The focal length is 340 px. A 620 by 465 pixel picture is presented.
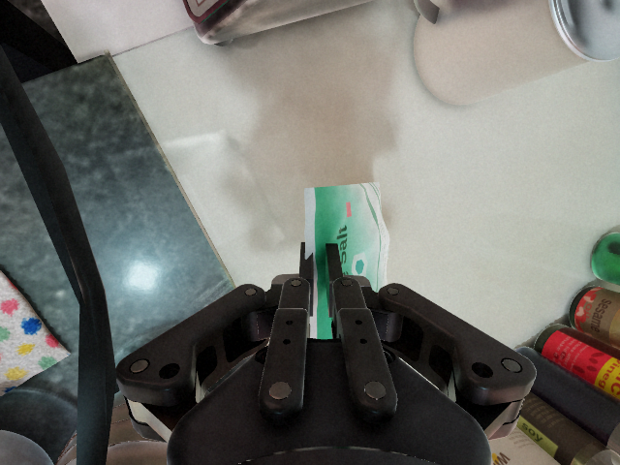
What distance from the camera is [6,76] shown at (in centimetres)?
6.1

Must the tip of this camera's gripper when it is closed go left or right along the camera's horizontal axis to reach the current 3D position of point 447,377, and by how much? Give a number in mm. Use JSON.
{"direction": "right", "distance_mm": 45}

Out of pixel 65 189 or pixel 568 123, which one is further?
pixel 568 123

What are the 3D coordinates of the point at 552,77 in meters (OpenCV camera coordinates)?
(0.289, -0.185, 0.401)

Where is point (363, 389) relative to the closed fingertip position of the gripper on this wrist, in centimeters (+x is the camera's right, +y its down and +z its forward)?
(1.0, 2.7, -9.9)

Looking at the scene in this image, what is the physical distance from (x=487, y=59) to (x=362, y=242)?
19.3 centimetres

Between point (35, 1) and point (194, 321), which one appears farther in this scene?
point (35, 1)

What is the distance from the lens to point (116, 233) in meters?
0.303

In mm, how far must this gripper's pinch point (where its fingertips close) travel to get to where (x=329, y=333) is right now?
44

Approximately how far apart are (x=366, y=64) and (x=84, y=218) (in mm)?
300

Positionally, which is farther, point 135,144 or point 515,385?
point 135,144

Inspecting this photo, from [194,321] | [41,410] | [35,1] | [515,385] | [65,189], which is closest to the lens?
[65,189]

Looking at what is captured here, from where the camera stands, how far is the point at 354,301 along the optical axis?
5.18 inches

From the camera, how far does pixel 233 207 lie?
1.080ft

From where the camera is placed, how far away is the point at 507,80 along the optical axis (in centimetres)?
29.1

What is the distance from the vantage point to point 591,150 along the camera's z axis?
1.442 feet

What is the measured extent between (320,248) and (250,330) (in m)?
0.060

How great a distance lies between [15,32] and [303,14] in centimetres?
59.2

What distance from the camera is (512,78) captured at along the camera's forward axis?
0.938 feet

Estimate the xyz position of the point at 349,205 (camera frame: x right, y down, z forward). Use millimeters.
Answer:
(25, -17, 212)

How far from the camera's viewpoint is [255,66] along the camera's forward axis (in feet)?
1.017

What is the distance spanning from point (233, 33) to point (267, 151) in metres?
0.101

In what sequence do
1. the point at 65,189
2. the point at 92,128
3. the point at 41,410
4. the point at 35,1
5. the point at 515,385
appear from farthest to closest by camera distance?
1. the point at 35,1
2. the point at 41,410
3. the point at 92,128
4. the point at 515,385
5. the point at 65,189

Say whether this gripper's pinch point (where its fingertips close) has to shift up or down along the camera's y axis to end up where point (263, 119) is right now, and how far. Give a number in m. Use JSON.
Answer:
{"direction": "up", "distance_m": 0.122}

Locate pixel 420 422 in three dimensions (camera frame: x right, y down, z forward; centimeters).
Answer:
(2.9, 5.0, 8.9)

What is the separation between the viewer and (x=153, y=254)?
1.031 feet

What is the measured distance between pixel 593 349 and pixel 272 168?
44.8 cm
